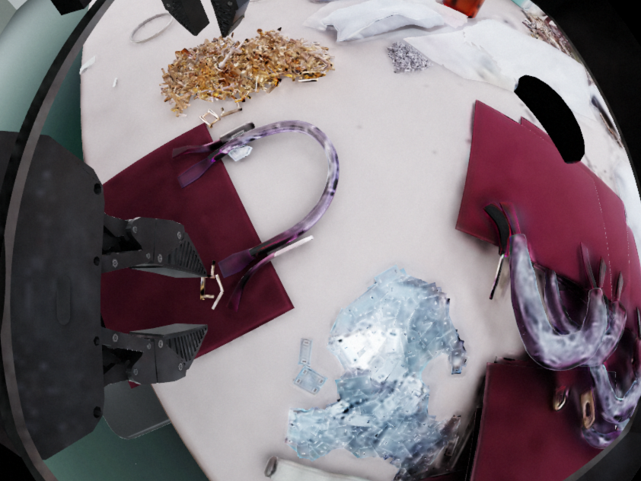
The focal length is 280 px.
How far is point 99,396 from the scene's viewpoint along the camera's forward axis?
0.174 feet

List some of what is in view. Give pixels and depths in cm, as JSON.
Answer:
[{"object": "translucent plastic bag", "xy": [521, 55], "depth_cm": 29.2}, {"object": "crumpled white sheet", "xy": [379, 8], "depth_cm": 29.7}]

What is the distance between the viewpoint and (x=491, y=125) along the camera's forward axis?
0.270m

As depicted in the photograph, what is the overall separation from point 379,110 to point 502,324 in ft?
0.860

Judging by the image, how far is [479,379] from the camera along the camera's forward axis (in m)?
0.222

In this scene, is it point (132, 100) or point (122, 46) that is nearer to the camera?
point (132, 100)

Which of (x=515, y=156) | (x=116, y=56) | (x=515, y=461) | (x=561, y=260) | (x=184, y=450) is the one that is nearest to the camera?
(x=515, y=461)

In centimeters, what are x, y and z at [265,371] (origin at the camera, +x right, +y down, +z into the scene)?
(-4.8, 11.6, 22.0)

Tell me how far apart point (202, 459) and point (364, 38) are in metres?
0.538

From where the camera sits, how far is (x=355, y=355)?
0.220m

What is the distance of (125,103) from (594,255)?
0.622 meters

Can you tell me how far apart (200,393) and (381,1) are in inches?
22.35

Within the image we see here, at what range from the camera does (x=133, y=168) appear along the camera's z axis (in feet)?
0.828

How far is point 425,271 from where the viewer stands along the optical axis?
0.243 meters

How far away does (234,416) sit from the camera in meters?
0.209

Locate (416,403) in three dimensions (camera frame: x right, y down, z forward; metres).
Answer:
(0.090, 0.146, 0.210)

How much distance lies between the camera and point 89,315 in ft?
0.187

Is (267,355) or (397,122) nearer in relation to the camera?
(267,355)
